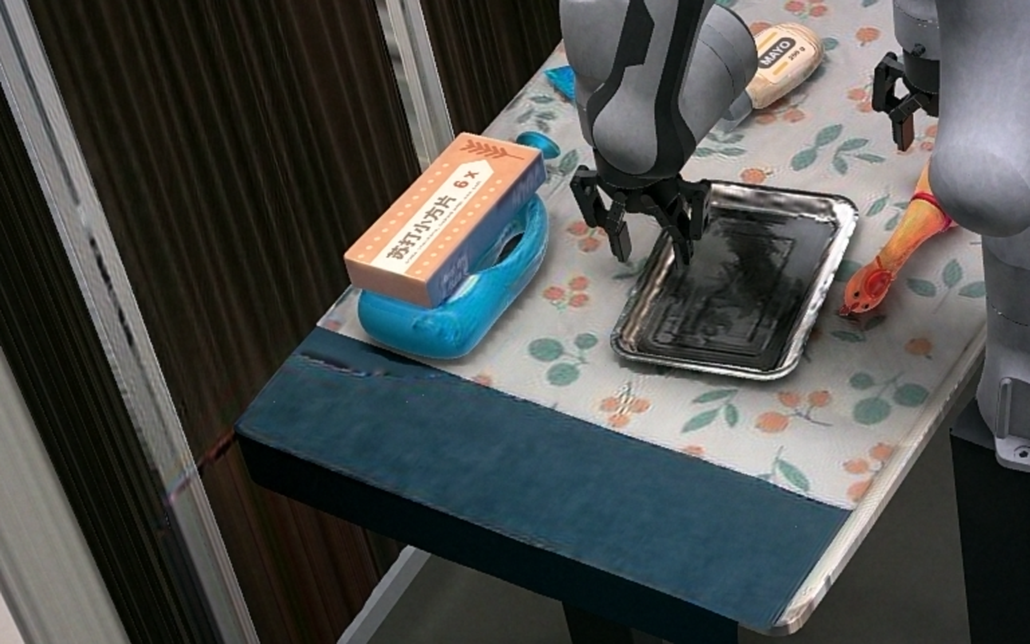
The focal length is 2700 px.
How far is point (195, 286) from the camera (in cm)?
276.2
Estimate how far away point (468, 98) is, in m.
3.19
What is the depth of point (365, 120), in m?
2.97
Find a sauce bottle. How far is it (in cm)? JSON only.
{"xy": [783, 39], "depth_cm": 280.1}
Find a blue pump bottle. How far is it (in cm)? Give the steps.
Location: (488, 303)
Edge pixels: (379, 342), (547, 247)
Apparent span = sqrt((547 - 379)^2 + (342 - 247)^2) = 193 px
Physical span: about 19.2 cm
Distance from the camera = focal length * physical span / apparent span = 2700 * 19.2 / 193 = 268.6 cm
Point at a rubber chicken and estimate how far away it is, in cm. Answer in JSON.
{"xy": [927, 222], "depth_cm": 255.4}
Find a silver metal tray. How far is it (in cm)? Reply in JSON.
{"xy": [718, 319], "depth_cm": 256.8}
